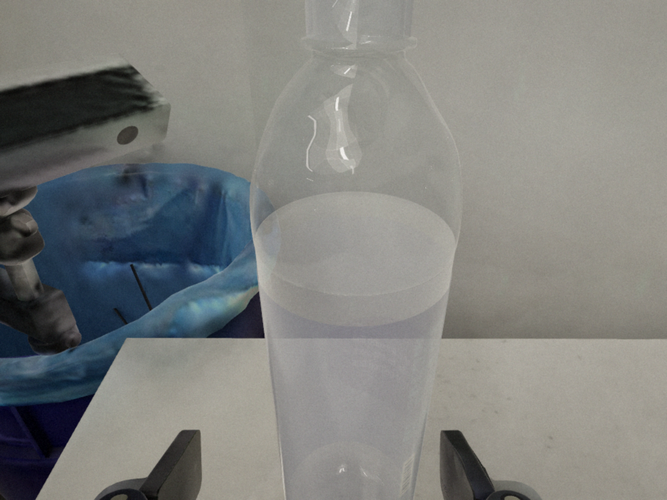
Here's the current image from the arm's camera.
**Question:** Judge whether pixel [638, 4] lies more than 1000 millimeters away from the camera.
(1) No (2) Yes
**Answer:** (1)

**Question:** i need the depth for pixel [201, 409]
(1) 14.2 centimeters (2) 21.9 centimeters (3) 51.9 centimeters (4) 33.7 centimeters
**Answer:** (4)

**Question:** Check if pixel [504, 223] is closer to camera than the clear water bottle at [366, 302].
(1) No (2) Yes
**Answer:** (1)

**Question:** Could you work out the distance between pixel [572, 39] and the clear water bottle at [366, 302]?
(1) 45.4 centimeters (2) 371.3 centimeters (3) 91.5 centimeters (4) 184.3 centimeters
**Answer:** (1)

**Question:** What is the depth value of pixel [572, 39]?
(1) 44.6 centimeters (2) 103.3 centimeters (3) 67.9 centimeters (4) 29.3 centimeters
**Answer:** (1)

